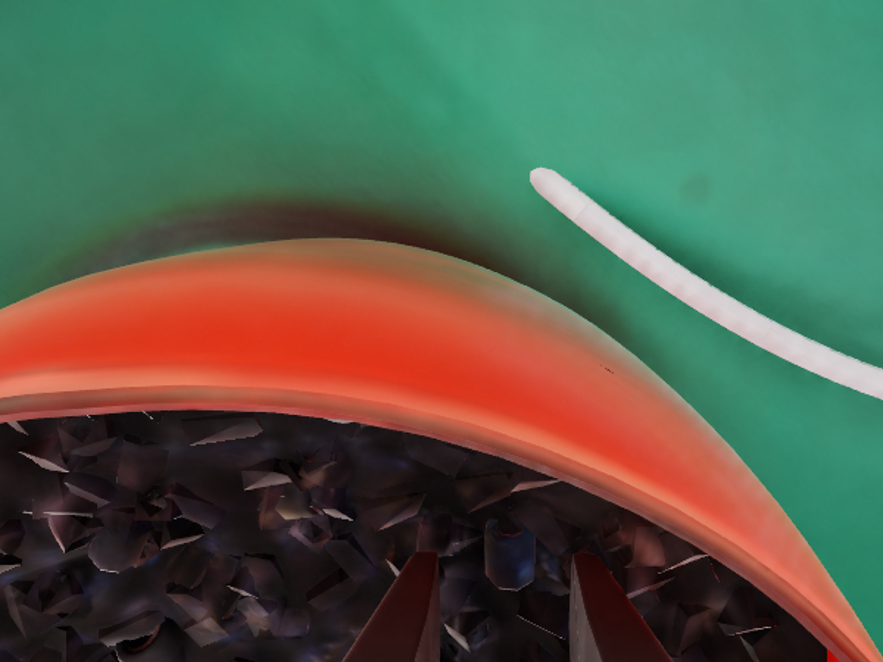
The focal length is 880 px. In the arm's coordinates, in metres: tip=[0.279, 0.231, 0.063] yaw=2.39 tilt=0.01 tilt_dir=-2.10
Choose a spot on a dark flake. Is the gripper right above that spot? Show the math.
Dark flake: at (169, 643)
Where the gripper would land: (504, 561)
Error right in the picture ~ -0.052 m
Error up in the picture ~ -0.024 m
Picture right, in the arm's axes = (cos(yaw), sin(yaw)) = (cos(2.39), sin(2.39)) = (-0.731, 0.683)
Picture up, in the arm's axes = (-sin(yaw), cos(yaw)) = (-0.683, -0.731)
Move = error right * picture right + error up * picture up = -0.052 * (-0.731, 0.683) + (-0.024) * (-0.683, -0.731) = (0.054, -0.018) m
New position = tip + move = (0.279, 0.231) + (0.054, -0.018) = (0.333, 0.213) m
Distance to move = sqrt(0.054**2 + (-0.018)**2) = 0.057 m
Lined up (within 0.02 m)? 0.057 >= 0.02, so no
